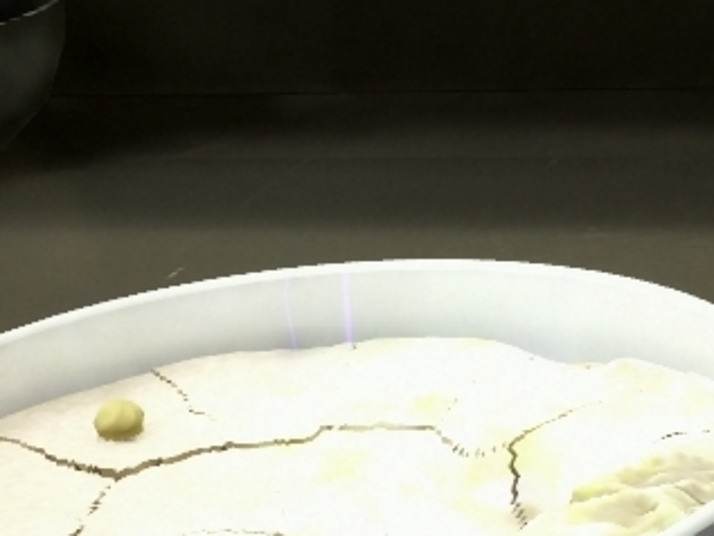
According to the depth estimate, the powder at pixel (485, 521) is 40.1 cm from the camera.
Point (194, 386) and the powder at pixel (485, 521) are 7.1 cm apart.
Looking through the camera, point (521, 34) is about 86.9 cm away.
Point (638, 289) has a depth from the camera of 42.6 cm.
